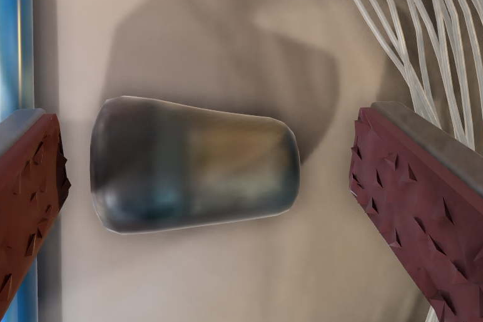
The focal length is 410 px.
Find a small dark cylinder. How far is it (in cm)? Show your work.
Position in the image: (182, 162)
Edges: (89, 165), (300, 165)
Span in the image = 300 - 89 = 211 px
Actual span ≈ 3.7 cm
Depth = focal length · actual span / span in the image = 410 · 3.7 / 211 = 7.2 cm
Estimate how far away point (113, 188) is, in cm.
6.8
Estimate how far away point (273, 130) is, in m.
0.075
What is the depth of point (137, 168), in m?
0.068
